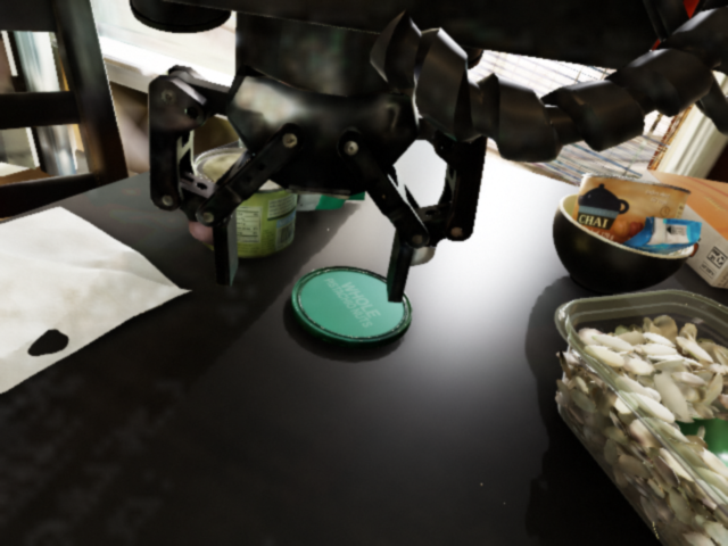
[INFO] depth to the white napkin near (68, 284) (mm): 308
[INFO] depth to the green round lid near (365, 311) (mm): 342
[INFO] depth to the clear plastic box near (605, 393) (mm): 248
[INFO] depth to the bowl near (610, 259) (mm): 376
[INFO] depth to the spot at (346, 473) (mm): 238
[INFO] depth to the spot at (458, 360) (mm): 324
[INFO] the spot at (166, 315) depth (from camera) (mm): 311
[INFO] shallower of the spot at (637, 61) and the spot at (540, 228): spot at (637, 61)
